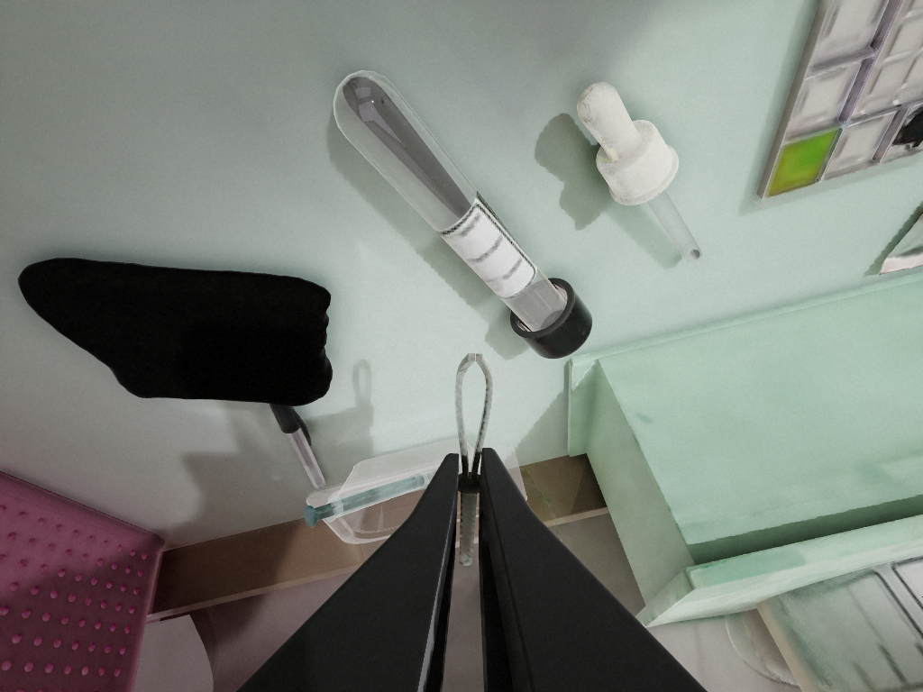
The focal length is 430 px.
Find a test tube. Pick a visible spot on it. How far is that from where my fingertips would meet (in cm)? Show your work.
Where the fingertips would meet: pixel (469, 469), depth ≈ 11.4 cm
Test tube: pixel (505, 270), depth ≈ 15.8 cm
Ahead = object depth - fingertip depth = 15.8 - 11.4 = 4.4 cm
Right of the fingertips ≈ 1.4 cm
Down from the fingertips ≈ -6.1 cm
Distance = √(ahead² + right² + down²) = √(4.4² + 1.4² + (-6.1)²) = 7.7 cm
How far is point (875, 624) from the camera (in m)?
0.185
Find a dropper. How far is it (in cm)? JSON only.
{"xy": [638, 173], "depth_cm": 13.6}
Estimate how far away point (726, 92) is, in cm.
14.5
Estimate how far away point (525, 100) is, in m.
0.137
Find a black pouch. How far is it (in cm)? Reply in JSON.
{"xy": [252, 323], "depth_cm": 16.7}
